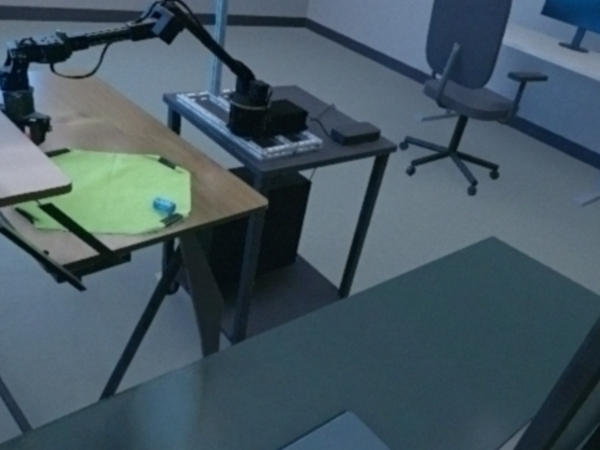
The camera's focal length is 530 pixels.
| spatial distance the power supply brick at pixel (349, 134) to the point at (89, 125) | 0.63m. |
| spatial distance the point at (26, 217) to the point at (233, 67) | 0.55m. |
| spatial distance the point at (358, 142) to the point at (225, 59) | 0.43m. |
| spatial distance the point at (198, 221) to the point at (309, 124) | 0.63m. |
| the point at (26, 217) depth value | 0.88m. |
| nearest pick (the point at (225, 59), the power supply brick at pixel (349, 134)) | The point at (225, 59). |
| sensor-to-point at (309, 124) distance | 1.50m. |
